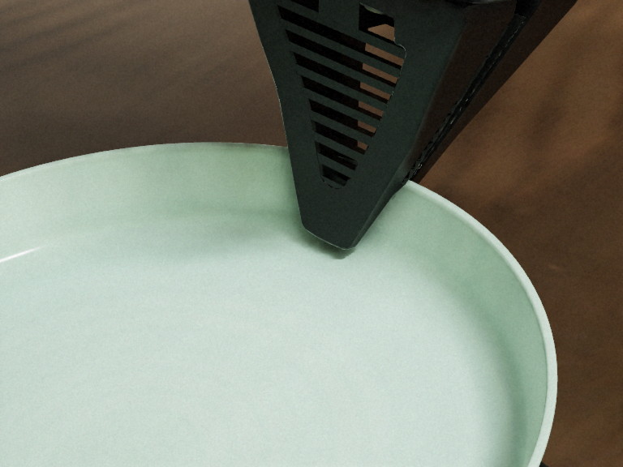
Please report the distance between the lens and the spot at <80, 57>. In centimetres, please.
72.1
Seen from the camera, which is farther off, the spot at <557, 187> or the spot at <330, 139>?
spot at <557, 187>
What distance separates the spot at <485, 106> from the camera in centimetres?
68.2
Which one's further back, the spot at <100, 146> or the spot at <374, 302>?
spot at <100, 146>
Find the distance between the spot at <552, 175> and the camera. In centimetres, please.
63.3
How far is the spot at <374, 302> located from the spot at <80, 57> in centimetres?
27.6
